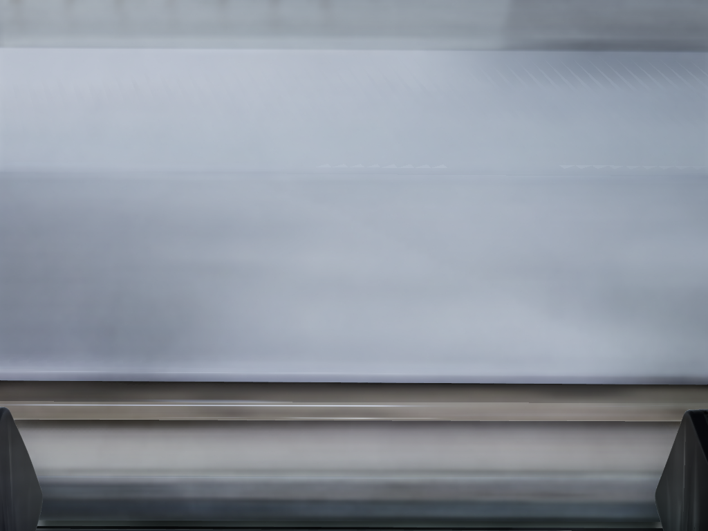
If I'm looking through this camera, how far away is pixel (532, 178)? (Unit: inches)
7.3 in
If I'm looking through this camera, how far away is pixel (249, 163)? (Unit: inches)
7.3 in
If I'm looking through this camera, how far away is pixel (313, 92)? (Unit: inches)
7.4 in
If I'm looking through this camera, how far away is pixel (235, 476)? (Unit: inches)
6.2 in
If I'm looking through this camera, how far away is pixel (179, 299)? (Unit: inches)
6.7 in
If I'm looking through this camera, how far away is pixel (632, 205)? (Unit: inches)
7.1 in
